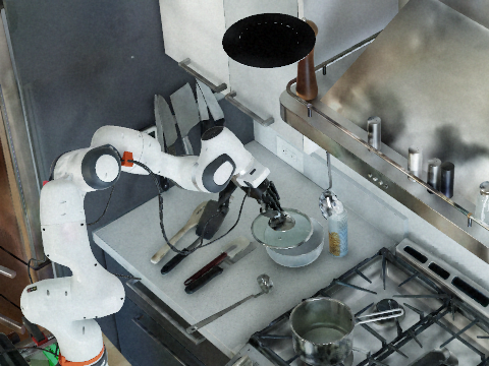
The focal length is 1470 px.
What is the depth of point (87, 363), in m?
3.760
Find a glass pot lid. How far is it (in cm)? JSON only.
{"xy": [269, 234], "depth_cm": 415.2}
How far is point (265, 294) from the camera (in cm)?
419.1
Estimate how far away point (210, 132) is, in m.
3.982
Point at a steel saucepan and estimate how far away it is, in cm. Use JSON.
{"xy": [329, 329], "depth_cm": 402.0}
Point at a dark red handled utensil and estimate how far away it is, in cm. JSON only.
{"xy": [232, 245], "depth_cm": 433.2}
